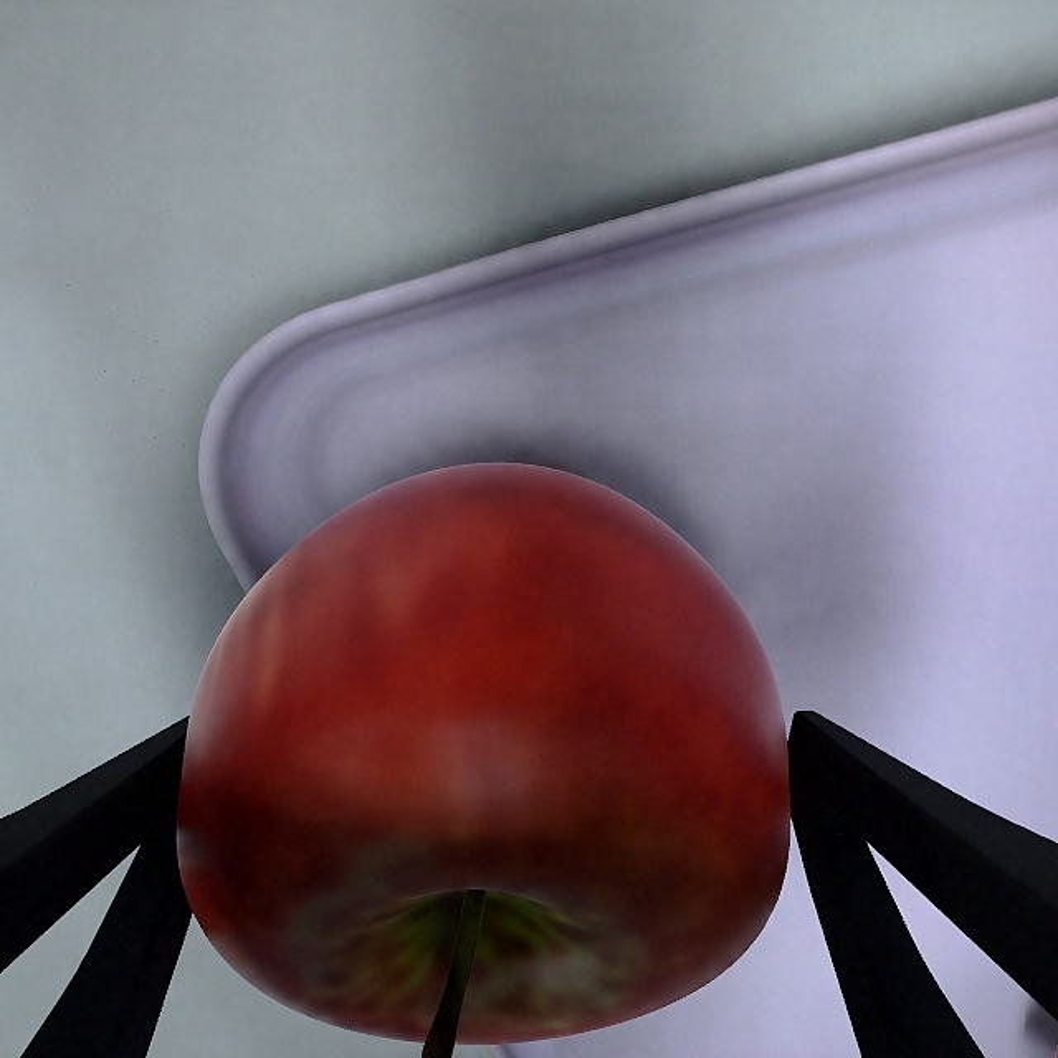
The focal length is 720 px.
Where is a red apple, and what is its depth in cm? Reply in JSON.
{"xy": [420, 853], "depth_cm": 6.9}
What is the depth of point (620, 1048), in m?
0.215
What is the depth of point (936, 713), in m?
0.158
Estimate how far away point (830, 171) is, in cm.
9.7
